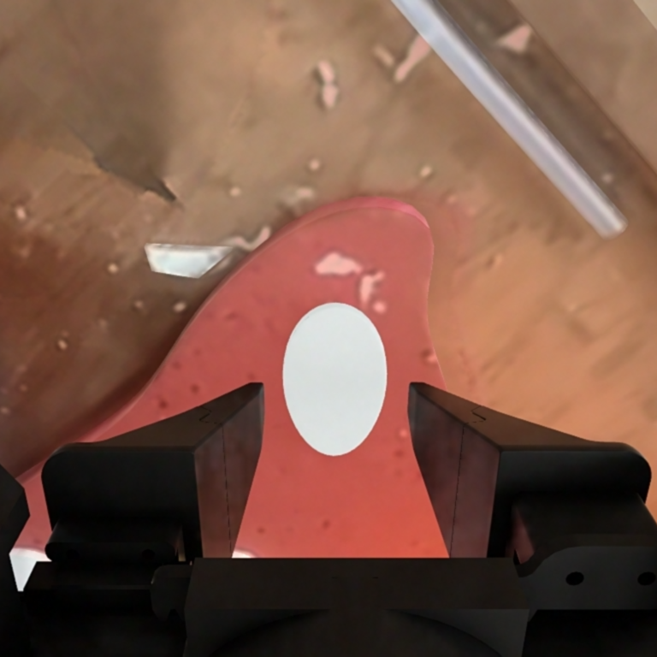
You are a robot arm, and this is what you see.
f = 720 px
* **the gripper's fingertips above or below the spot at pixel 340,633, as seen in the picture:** above
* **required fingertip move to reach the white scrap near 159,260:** 5.2 cm left, 3.2 cm up and 2.4 cm forward
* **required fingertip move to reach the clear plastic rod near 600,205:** 7.4 cm right, 5.0 cm up and 1.9 cm forward
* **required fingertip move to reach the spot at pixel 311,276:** 0.7 cm left, 3.1 cm up and 1.4 cm forward
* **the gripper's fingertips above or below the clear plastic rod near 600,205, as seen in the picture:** below
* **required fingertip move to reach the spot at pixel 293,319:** 1.2 cm left, 1.7 cm up and 1.4 cm forward
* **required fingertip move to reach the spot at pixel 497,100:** 4.2 cm right, 7.9 cm up and 1.8 cm forward
